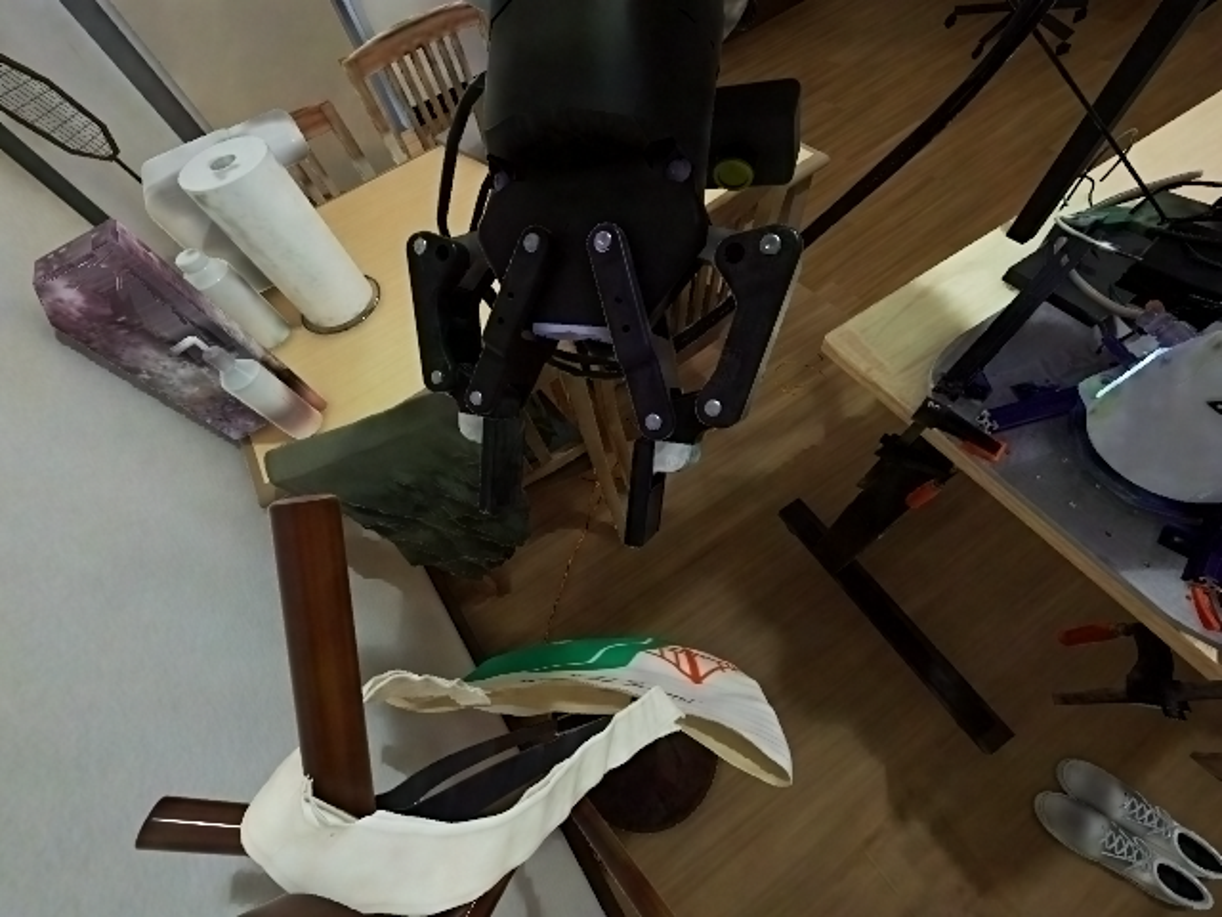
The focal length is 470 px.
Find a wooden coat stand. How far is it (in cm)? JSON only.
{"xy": [316, 703], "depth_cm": 14.1}
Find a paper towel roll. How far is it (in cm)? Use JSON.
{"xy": [285, 218], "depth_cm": 75.5}
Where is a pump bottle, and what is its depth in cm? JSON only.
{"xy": [270, 398], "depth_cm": 71.8}
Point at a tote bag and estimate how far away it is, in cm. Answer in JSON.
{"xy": [319, 841], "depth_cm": 13.8}
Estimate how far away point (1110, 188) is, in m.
0.74
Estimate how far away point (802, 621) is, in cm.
127.0
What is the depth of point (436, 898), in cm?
15.2
